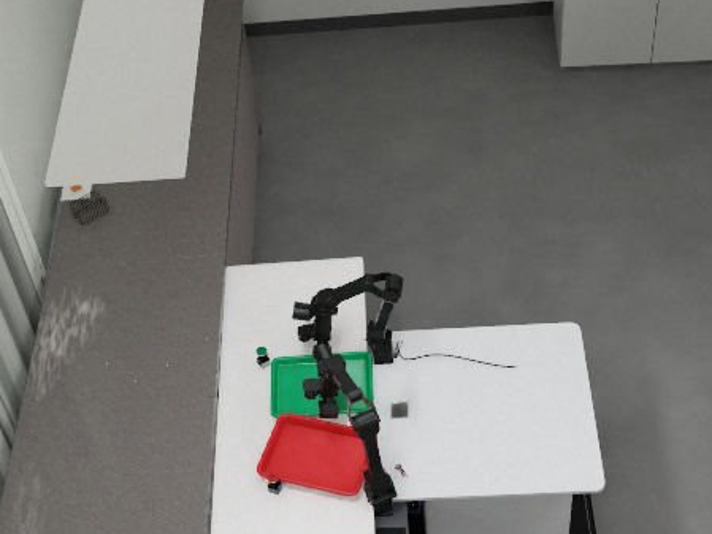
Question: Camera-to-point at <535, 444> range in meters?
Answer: Estimated at 4.15 m.

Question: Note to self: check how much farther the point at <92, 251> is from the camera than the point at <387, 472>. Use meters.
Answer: That's about 0.62 m.

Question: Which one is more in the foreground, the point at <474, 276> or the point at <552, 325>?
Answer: I'd say the point at <552, 325>.

